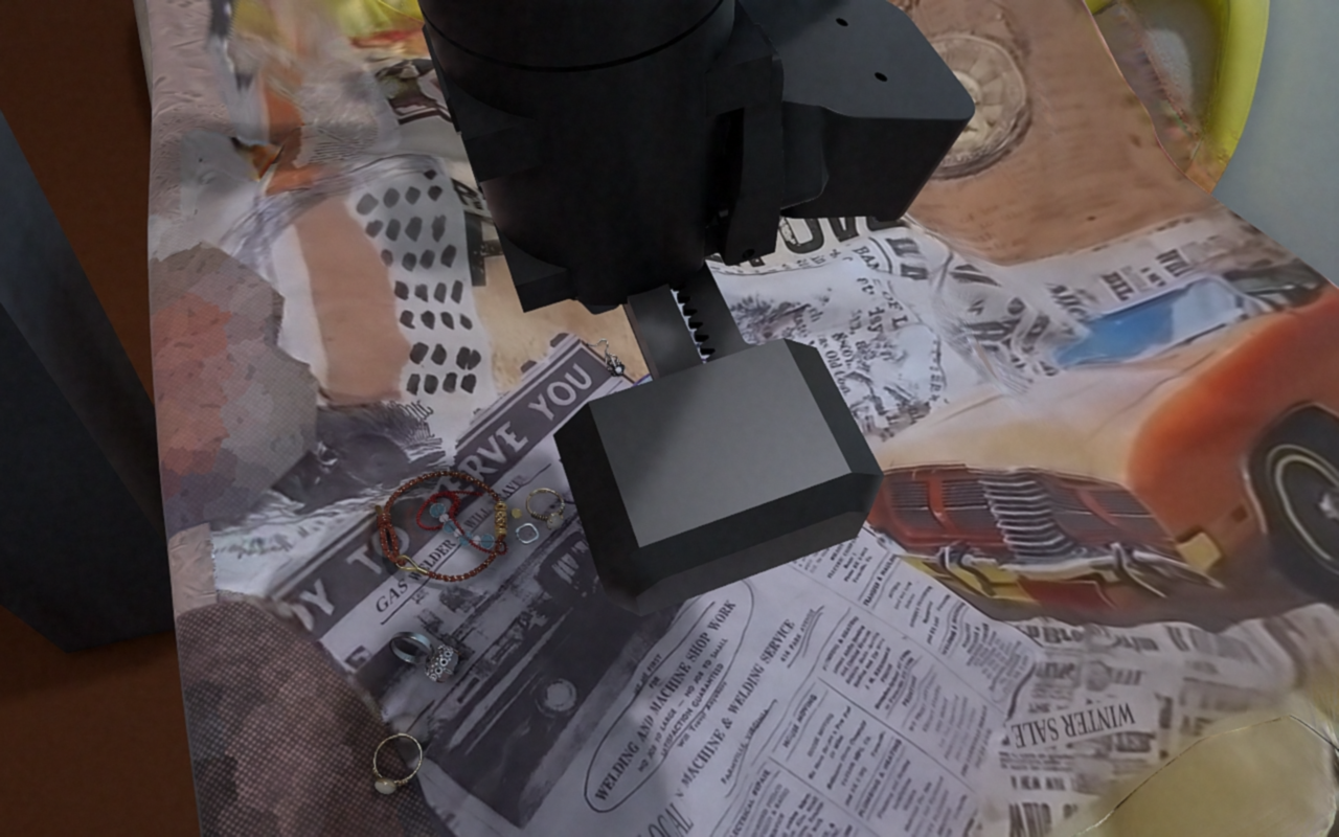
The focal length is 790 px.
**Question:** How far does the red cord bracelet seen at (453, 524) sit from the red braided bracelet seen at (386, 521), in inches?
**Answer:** 1.2 in

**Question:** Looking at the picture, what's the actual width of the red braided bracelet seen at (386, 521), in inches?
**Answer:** 2.4 in

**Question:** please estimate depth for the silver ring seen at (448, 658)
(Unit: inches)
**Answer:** 13.4 in

